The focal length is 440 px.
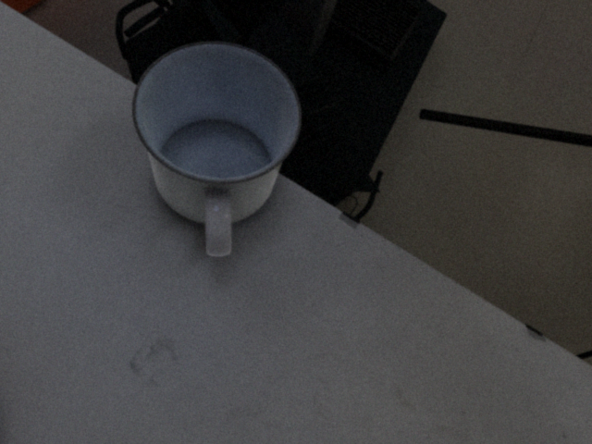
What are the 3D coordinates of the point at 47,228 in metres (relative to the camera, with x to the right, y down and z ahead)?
(-0.188, 0.005, 0.340)

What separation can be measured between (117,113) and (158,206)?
0.09 m

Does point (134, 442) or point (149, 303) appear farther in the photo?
point (149, 303)

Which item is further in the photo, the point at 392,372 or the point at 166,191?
the point at 392,372

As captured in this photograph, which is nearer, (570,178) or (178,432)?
(178,432)

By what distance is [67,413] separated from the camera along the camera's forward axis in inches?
11.98

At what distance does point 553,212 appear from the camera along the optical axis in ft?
3.61

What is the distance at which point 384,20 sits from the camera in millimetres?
1003

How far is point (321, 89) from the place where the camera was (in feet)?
2.81

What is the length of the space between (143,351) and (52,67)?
9.96 inches

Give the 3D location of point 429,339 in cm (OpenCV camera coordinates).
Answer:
(11.5, 10.0, 37.2)

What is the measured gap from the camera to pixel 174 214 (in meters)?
0.36

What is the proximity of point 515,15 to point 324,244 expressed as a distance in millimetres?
1299

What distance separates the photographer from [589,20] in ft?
4.50

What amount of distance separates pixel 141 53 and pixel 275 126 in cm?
57.7

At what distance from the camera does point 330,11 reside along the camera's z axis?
2.845 feet

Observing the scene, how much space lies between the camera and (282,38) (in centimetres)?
81.3
